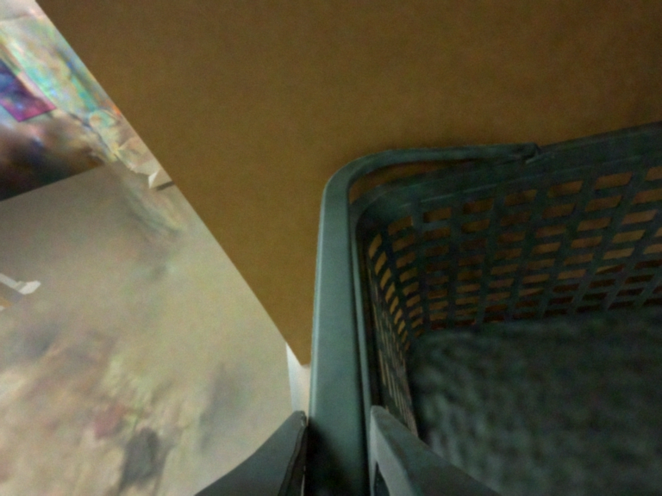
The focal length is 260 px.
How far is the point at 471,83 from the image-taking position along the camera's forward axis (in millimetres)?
200

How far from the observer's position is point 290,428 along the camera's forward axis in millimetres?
67

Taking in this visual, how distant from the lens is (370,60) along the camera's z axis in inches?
6.93

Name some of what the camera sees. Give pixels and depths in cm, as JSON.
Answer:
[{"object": "dark grey plastic basket", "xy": [555, 435], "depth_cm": 27.3}]

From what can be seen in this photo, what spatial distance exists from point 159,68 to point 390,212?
0.19m

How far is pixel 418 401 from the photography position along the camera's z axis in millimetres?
323

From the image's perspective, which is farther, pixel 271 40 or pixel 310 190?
pixel 310 190

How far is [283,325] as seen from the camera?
0.36 meters

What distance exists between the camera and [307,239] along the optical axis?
0.892 ft

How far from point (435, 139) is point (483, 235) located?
0.11 meters

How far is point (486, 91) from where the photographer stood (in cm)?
20.7

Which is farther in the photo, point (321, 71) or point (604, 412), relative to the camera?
point (604, 412)

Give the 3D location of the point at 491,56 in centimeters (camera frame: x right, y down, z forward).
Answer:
(11.5, -13.8, 19.0)

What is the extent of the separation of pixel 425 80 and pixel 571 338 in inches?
14.12

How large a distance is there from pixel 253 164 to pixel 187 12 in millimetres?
92

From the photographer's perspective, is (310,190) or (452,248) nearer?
(310,190)

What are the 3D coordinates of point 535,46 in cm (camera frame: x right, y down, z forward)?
(14.8, -14.6, 19.1)

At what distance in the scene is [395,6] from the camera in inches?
6.25
